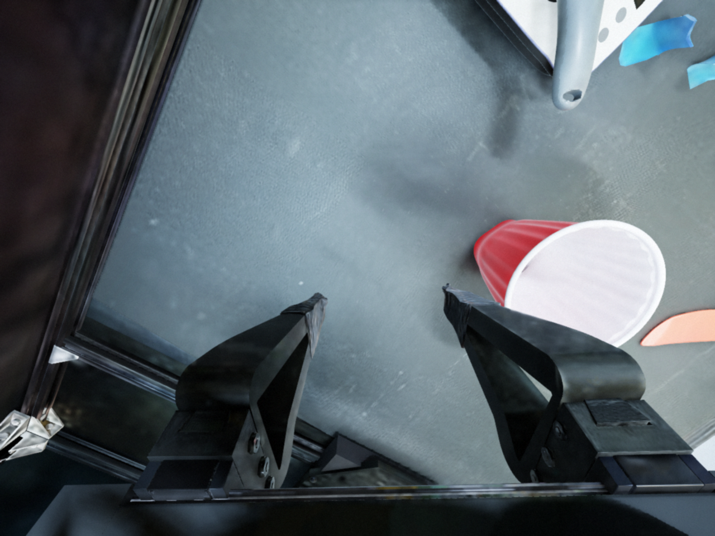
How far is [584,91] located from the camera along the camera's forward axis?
18.6 centimetres

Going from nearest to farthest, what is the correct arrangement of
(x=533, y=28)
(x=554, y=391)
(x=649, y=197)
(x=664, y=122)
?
(x=554, y=391) → (x=533, y=28) → (x=664, y=122) → (x=649, y=197)

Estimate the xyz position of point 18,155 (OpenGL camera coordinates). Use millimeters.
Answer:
(-232, 77, -195)

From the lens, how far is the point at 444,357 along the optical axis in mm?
335

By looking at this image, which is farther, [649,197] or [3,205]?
[649,197]

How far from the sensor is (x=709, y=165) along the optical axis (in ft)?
0.858

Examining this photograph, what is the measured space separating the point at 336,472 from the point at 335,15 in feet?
1.508

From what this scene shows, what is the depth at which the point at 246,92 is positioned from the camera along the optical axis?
0.249 meters

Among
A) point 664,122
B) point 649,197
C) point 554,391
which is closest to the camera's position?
point 554,391

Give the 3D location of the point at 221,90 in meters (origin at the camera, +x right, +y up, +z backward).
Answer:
(-0.118, 0.155, -0.249)

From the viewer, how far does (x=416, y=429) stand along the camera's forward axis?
0.373m

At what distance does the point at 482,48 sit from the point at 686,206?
24.8 centimetres

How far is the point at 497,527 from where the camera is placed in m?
0.052

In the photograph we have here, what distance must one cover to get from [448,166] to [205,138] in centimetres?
22.5

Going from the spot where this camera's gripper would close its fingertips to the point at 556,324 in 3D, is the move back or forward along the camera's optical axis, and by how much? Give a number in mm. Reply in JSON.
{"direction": "back", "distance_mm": 58}

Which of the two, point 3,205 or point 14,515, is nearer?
point 3,205

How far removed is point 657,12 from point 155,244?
1.593 ft

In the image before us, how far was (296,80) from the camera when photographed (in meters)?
0.245

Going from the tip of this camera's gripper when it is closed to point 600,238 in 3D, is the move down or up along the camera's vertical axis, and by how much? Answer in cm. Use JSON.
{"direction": "up", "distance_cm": 3.5}

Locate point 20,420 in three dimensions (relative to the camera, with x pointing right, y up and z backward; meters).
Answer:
(-0.413, -0.187, -0.350)

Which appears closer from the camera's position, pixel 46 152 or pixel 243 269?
pixel 46 152

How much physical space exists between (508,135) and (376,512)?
292 mm

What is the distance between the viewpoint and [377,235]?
28.9cm

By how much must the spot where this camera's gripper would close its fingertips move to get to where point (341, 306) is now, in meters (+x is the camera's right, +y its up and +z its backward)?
(-0.032, -0.029, -0.166)

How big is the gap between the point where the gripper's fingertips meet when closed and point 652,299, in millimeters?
184

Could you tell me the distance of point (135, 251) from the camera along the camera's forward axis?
0.981ft

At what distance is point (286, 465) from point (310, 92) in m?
0.267
